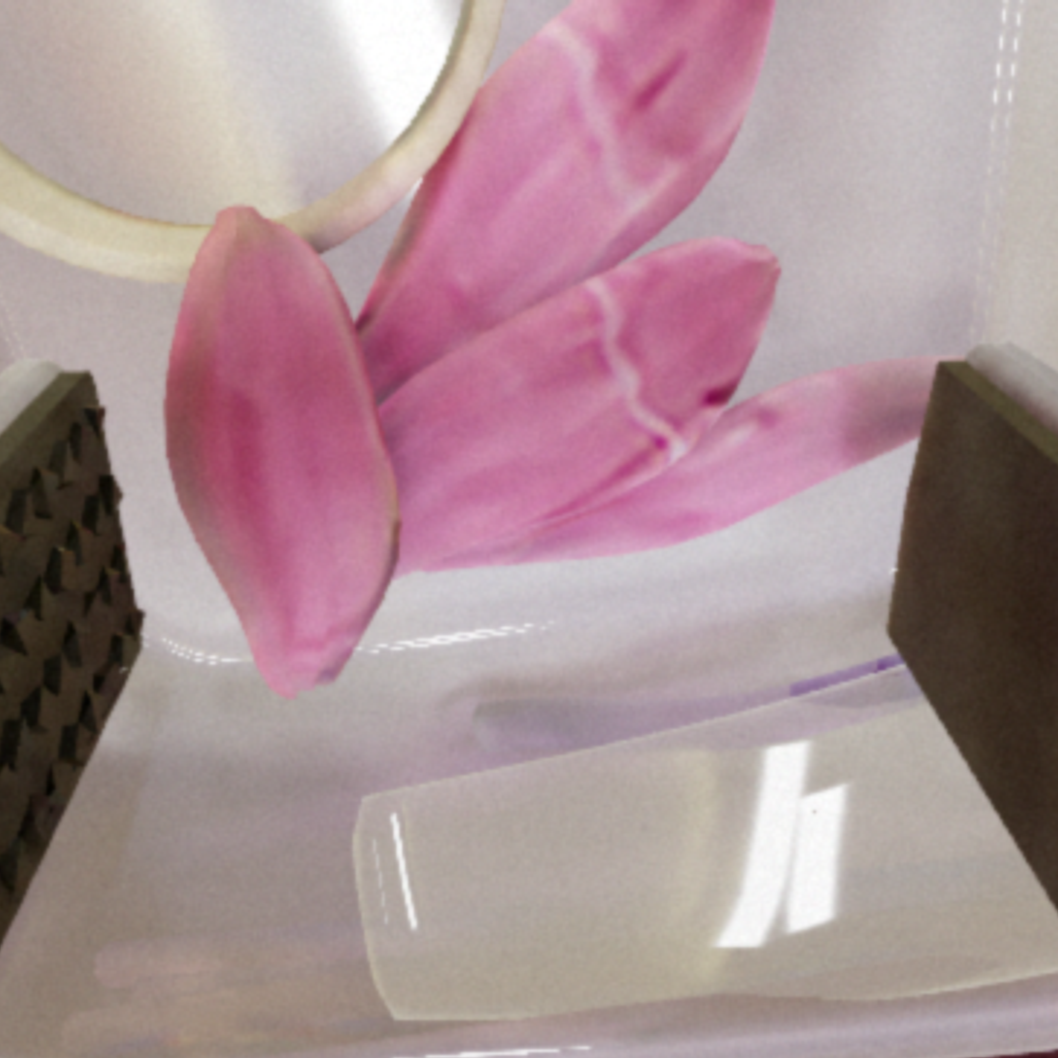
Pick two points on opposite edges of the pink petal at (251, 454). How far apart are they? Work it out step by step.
Real size ≈ 1.9 cm
Edge pixels: (172, 474), (381, 422)
Size in pixels = √((381 - 172)² + (474 - 422)²) = 215 px
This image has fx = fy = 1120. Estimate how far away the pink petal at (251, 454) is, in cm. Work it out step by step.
Depth = focal length · real size / size in pixels = 1120 · 1.9 / 215 = 9.9 cm
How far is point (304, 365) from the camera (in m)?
0.09
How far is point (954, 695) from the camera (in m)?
0.08
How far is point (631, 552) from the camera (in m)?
0.12
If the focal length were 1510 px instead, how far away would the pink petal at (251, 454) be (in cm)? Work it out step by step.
Depth = focal length · real size / size in pixels = 1510 · 1.9 / 215 = 13.3 cm
